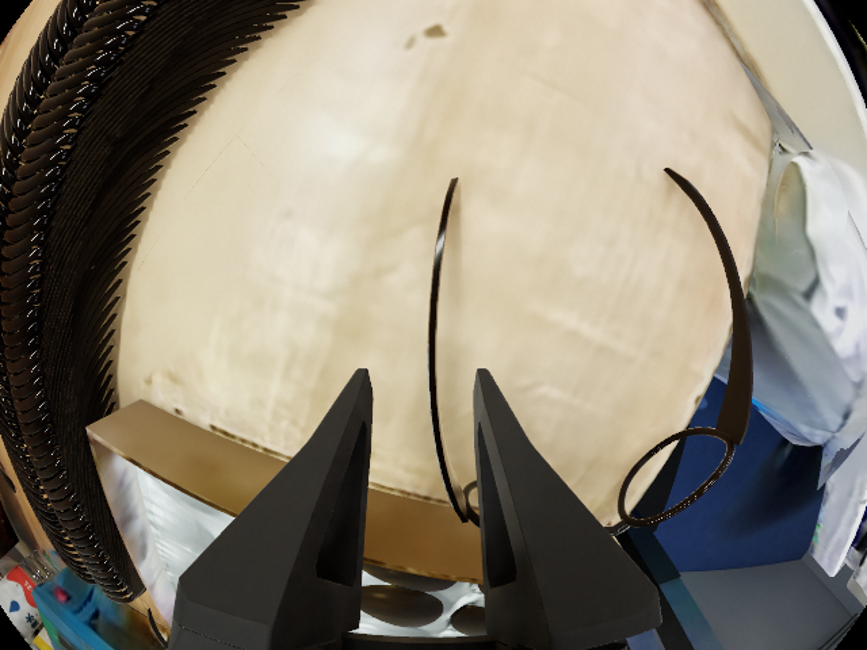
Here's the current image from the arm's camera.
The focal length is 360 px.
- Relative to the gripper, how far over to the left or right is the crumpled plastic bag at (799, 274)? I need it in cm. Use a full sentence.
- Centering the tool tip on the crumpled plastic bag at (799, 274) calls for a sideways translation of 19.1cm right.
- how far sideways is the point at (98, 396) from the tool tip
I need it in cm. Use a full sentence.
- Lining my fingers up with the point at (98, 396) takes a sideways move of 19.8cm left.
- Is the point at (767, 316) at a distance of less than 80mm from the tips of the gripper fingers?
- Nope
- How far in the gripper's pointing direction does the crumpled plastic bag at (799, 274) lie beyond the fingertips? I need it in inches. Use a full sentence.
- The forward offset of the crumpled plastic bag at (799, 274) from the gripper's fingertips along the gripper's pointing direction is 1.3in.
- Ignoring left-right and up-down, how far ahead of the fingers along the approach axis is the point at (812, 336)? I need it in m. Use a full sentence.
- In the gripper's forward direction, the gap from the tips to the point at (812, 336) measures 0.018m.
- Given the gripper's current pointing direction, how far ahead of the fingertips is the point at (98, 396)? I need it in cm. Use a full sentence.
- Looking down the gripper's axis, the fingertips are behind the point at (98, 396) by 0.8cm.
